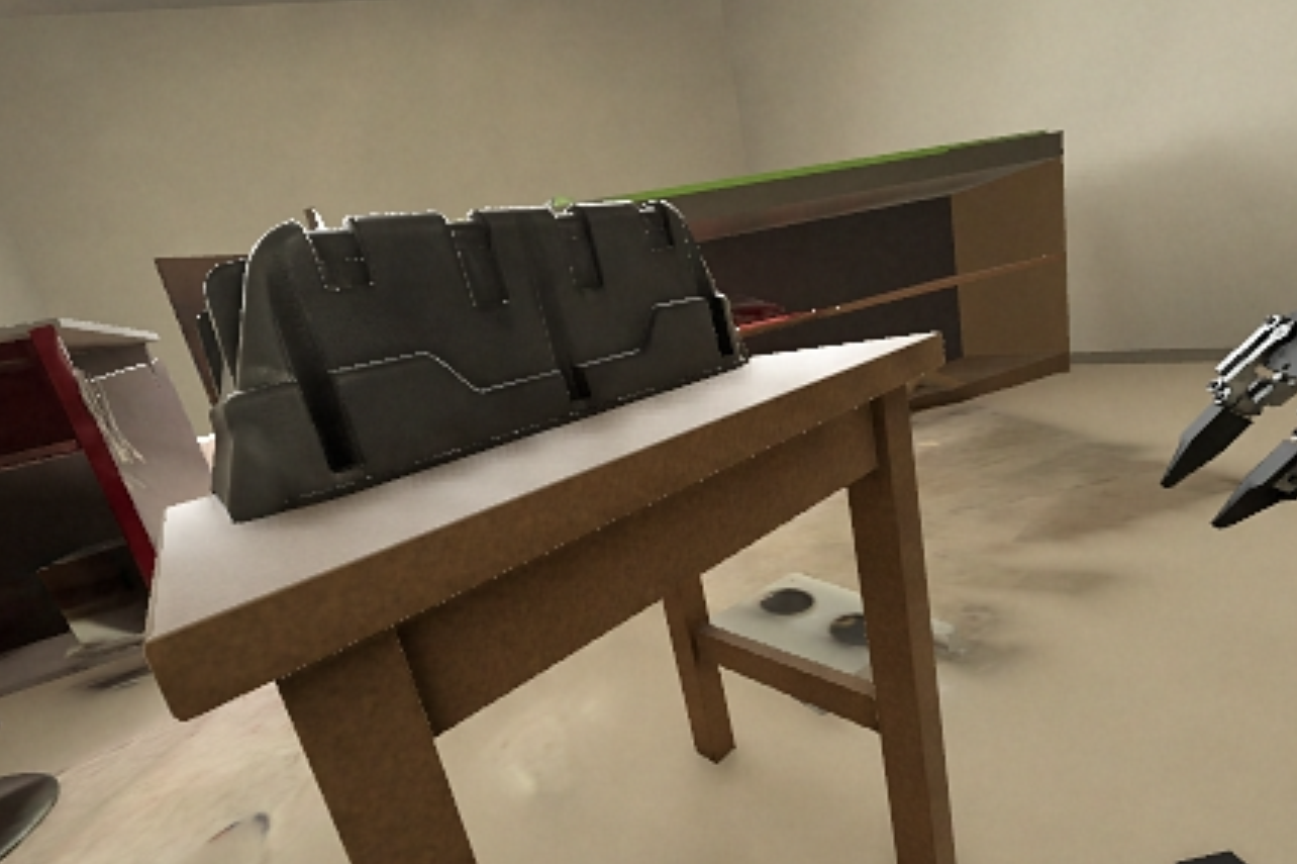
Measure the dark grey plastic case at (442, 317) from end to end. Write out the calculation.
Actual size ≈ 32.0 cm
Edges: (215, 391), (693, 236)
Size in pixels = √((693 − 215)² + (391 − 236)²) = 503 px
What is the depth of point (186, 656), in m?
0.142
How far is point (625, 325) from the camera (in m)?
0.387
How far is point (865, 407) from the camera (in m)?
0.381
